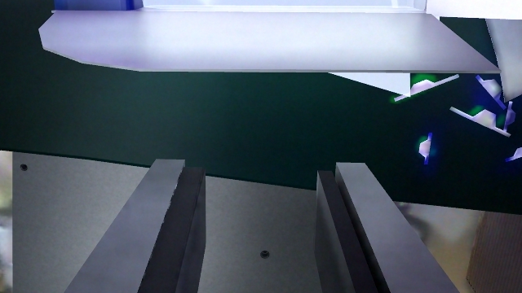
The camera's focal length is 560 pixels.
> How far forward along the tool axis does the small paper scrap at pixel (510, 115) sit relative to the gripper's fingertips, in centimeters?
I'd say 26.3 centimeters.
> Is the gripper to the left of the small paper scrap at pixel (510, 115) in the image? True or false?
True
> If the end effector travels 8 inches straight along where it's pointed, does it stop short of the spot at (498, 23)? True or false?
True
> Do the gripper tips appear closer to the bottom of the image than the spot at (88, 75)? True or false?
True.
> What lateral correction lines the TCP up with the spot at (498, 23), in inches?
Probably 5.7 inches right.
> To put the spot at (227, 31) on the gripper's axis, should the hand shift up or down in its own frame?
Move up.
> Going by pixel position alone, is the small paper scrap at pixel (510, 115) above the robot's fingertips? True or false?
True.
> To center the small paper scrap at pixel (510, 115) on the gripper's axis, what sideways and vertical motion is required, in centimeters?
It's 16.0 centimeters right and 5.6 centimeters down.
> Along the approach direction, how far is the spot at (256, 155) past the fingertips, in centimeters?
Something like 26.7 centimeters.
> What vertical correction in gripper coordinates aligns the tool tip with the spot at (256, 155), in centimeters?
The gripper should go 8.3 centimeters down.
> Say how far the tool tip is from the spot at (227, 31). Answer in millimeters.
Roughly 31 millimeters.
